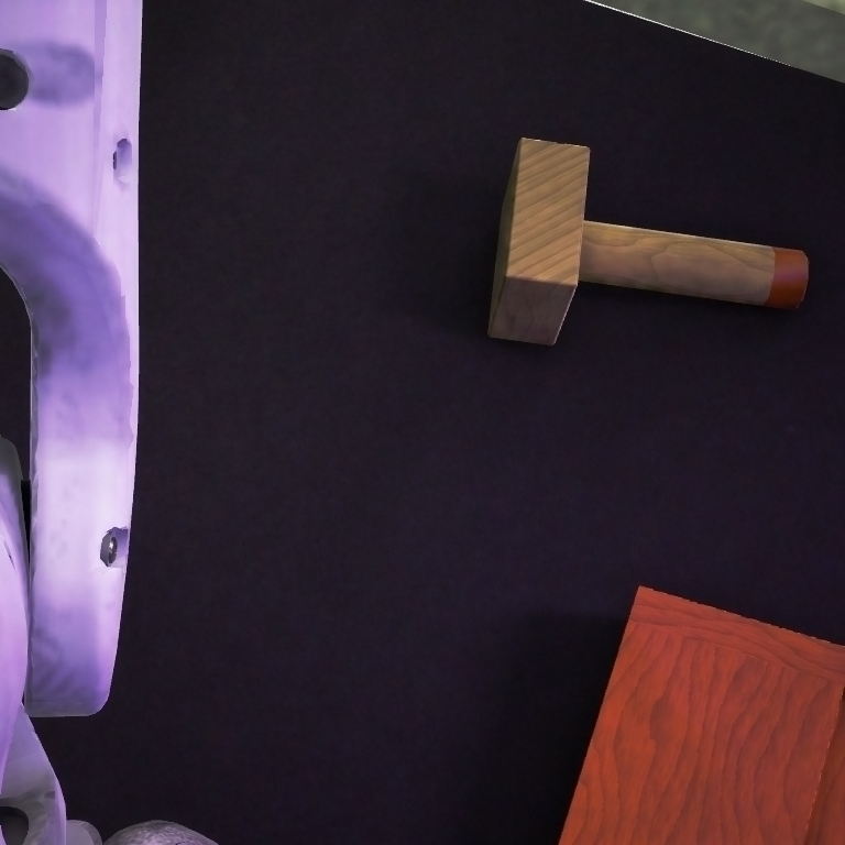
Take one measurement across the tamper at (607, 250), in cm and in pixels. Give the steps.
Actual size ≈ 10.8 cm
Edges: (498, 236), (808, 278)
Size in the image = sqrt((808 - 498)^2 + (278 - 236)^2) = 313 px
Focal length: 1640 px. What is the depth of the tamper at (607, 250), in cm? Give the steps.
Depth = focal length * actual size / size in the image = 1640 * 10.8 / 313 = 56.6 cm
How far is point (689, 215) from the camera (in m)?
0.591
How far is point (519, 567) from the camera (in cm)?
55.2
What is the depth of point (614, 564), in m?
0.548
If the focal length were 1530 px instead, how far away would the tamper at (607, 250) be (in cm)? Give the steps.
Depth = focal length * actual size / size in the image = 1530 * 10.8 / 313 = 52.8 cm
